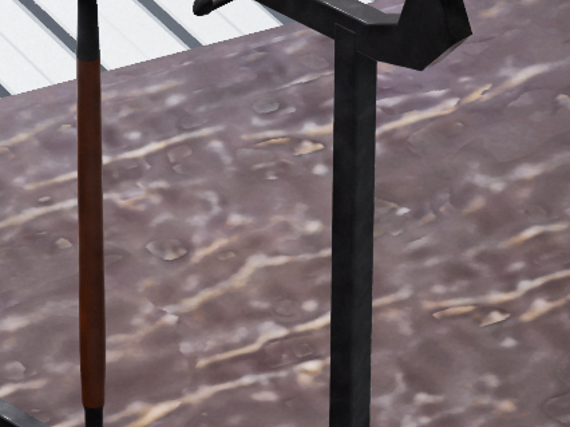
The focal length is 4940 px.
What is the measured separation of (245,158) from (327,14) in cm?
55.3

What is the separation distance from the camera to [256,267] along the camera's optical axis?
1921mm

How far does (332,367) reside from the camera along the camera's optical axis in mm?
1500

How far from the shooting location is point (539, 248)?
6.344 ft

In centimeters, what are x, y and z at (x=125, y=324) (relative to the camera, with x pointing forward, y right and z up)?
(188.5, -6.1, -4.2)

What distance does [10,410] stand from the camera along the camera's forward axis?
5.392ft

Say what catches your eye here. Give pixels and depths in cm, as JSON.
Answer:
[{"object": "brush", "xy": [87, 84], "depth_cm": 152.0}]

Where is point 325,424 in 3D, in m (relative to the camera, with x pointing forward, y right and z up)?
(1.829, 0.015, -0.078)

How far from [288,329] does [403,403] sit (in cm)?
6.5

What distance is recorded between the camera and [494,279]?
191.5 cm

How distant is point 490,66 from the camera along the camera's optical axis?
6.736 ft

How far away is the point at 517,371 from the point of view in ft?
6.103

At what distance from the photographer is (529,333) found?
188.2 cm

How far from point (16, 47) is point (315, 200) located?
0.568 ft
